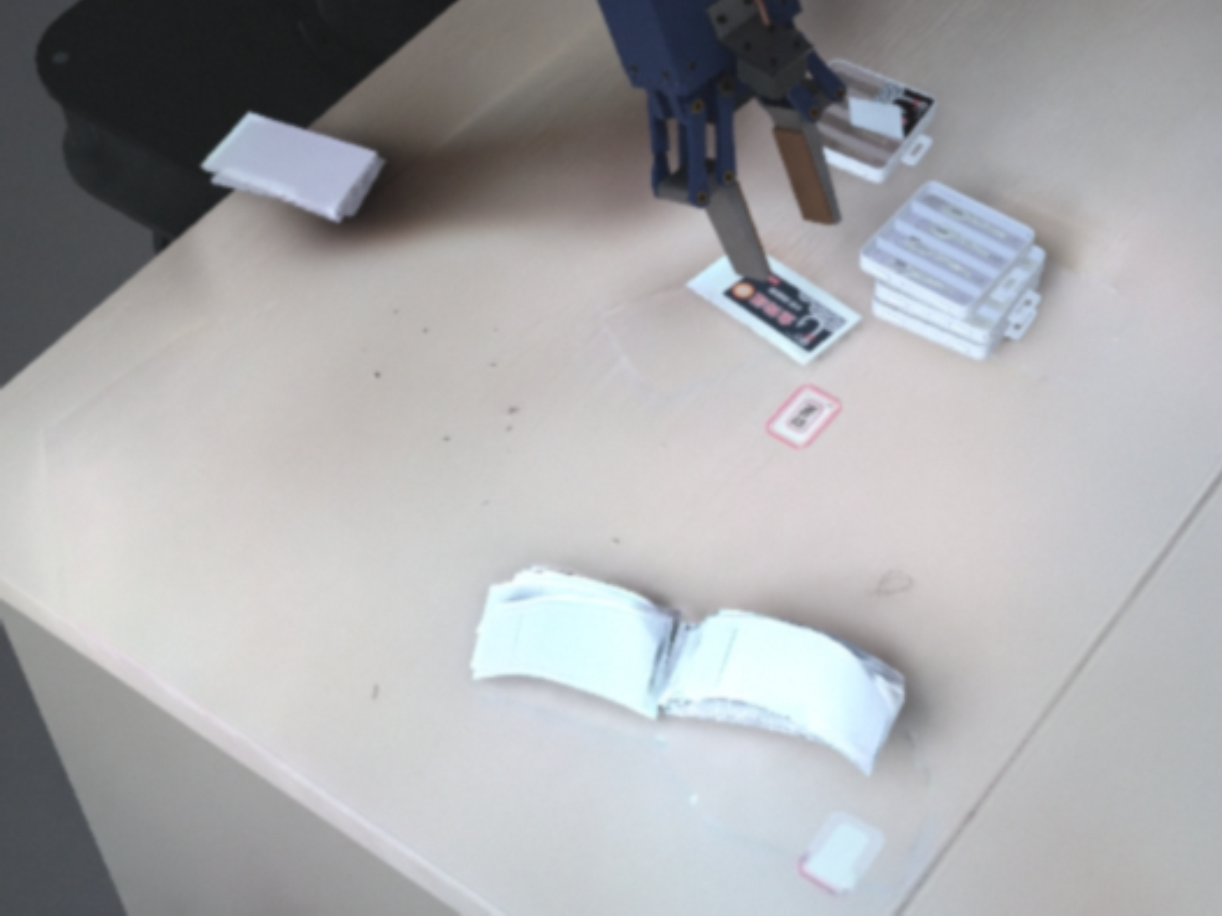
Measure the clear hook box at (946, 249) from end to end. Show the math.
Actual size ≈ 7.5 cm
Endpoints: (888, 220), (1019, 286)
Size in the image = √((1019 − 888)² + (286 − 220)²) = 147 px
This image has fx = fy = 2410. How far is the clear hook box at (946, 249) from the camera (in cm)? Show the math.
Distance = focal length × actual size / size in the image = 2410 × 7.5 / 147 = 123.0 cm
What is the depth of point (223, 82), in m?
1.858
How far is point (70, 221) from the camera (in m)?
2.296
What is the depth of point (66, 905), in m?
1.850
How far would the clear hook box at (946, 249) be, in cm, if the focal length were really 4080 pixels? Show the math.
Distance = focal length × actual size / size in the image = 4080 × 7.5 / 147 = 208.2 cm
